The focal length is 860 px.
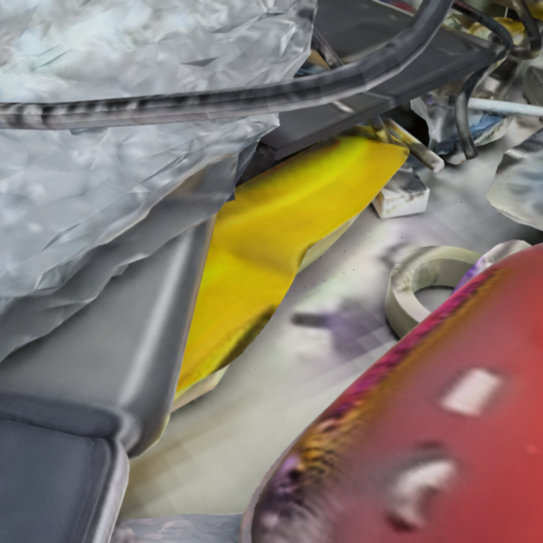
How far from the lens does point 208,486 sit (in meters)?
0.200

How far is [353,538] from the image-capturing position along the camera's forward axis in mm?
140

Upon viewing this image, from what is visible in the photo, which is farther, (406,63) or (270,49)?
(270,49)

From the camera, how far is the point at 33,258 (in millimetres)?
141

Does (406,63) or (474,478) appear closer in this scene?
(406,63)

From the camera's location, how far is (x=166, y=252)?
19.4 cm

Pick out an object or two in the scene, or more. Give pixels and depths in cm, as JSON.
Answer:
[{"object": "dark grey cable", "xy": [392, 58], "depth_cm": 7.8}]

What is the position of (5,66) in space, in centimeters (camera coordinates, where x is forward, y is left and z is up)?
(14.8, 4.6, 3.5)

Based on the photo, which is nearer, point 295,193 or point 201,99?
point 201,99

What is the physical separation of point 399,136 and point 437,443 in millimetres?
163

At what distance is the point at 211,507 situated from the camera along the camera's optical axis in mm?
196

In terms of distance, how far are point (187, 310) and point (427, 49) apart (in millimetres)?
154

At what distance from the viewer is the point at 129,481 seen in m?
0.200

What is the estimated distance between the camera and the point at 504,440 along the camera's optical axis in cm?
14.5

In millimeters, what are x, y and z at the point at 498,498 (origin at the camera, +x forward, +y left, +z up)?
(139, -37, -37)

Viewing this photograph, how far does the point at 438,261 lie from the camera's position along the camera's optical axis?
0.249 metres

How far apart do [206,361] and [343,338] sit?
5.2 centimetres

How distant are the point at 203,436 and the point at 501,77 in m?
0.194
